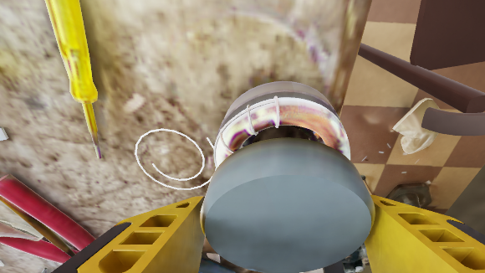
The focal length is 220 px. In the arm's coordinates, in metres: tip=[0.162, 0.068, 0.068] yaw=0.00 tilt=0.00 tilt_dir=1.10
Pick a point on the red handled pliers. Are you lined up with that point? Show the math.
Red handled pliers: pixel (17, 189)
Spot straight below the gripper: (278, 138)
Offset right in the picture: about -0.231 m
Offset up in the picture: about -0.046 m
Picture right, in the arm's axes = (cos(yaw), sin(yaw)) = (cos(0.00), sin(0.00)) = (1.000, 0.000)
Picture up, in the arm's axes = (-sin(yaw), cos(yaw)) = (0.000, 1.000)
Move = offset right * picture right + offset up * picture up = -0.231 * (1.000, 0.000) + (-0.046) * (0.000, 1.000) = (-0.231, -0.046) m
Target = tip + move = (0.162, 0.068) + (-0.231, -0.046) = (-0.069, 0.022) m
Distance to move = sqrt((-0.231)^2 + (-0.046)^2) = 0.236 m
Lined up (within 0.02 m)? 0.236 >= 0.02, so no
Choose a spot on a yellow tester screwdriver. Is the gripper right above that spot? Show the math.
Yellow tester screwdriver: pixel (65, 7)
Spot straight below the gripper: (278, 138)
Offset right in the picture: about -0.114 m
Offset up in the picture: about 0.085 m
Picture right, in the arm's axes = (cos(yaw), sin(yaw)) = (cos(0.00), sin(0.00)) = (1.000, 0.000)
Picture up, in the arm's axes = (-sin(yaw), cos(yaw)) = (0.000, 1.000)
Move = offset right * picture right + offset up * picture up = -0.114 * (1.000, 0.000) + 0.085 * (0.000, 1.000) = (-0.114, 0.085) m
Target = tip + move = (0.162, 0.068) + (-0.114, 0.085) = (0.048, 0.153) m
Distance to move = sqrt((-0.114)^2 + 0.085^2) = 0.142 m
Lined up (within 0.02 m)? 0.142 >= 0.02, so no
